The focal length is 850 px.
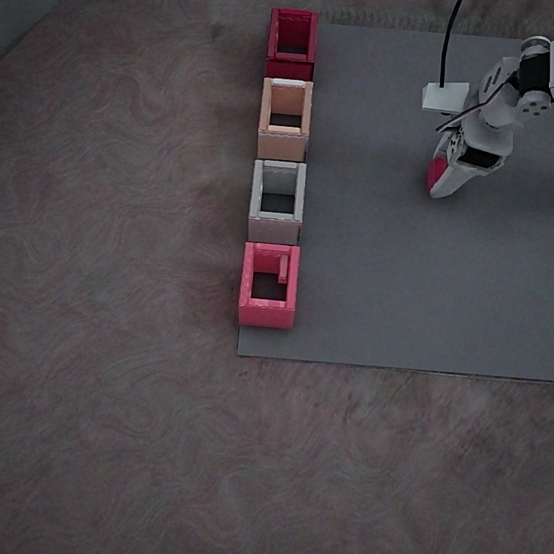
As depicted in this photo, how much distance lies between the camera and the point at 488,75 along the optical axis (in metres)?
0.74

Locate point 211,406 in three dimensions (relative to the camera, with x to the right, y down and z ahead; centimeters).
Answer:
(-5.8, 11.4, 75.3)

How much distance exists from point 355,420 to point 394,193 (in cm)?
23.1

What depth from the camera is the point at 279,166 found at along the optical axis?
79.1 cm

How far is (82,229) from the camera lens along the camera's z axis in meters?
0.82

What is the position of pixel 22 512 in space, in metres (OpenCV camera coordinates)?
(-0.213, 0.197, 0.712)

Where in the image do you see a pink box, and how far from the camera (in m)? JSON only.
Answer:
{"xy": [286, 256], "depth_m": 0.761}

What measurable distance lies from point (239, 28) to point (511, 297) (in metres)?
0.41

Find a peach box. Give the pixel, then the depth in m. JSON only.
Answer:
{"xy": [277, 94], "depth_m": 0.843}

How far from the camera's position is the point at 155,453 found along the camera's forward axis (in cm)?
73.5

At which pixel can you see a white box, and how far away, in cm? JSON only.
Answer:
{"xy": [270, 179], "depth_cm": 81.1}

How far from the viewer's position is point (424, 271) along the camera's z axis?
807mm

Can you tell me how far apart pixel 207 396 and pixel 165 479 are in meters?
0.08

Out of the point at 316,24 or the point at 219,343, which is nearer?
the point at 219,343

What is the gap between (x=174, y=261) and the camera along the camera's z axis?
0.81 m

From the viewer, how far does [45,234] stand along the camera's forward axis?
2.674ft

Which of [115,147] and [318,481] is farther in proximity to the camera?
[115,147]

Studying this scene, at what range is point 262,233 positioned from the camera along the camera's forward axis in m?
0.80

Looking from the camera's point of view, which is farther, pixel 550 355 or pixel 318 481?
pixel 550 355

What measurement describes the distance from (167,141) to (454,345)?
0.35 m

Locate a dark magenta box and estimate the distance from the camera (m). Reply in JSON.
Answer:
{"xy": [289, 20], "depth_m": 0.871}
